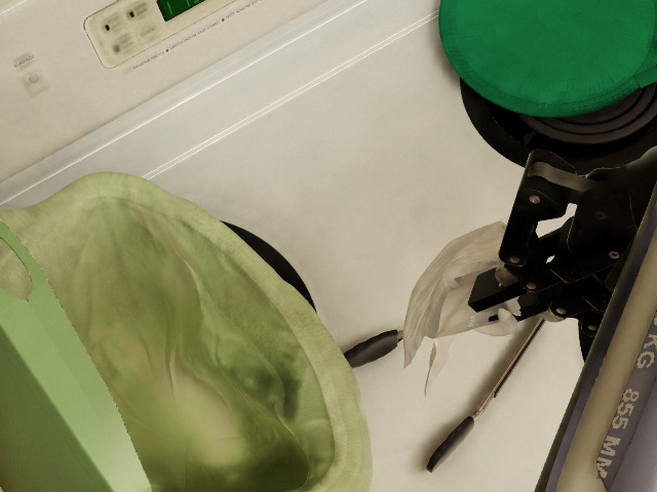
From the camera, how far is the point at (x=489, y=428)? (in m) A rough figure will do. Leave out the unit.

1.16

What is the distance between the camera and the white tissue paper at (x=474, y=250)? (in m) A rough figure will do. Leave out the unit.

0.83

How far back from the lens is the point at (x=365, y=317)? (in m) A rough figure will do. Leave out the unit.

1.21

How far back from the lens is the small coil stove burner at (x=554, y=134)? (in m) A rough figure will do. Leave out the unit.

1.25

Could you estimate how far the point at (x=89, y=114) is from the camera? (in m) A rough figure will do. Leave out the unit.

1.16

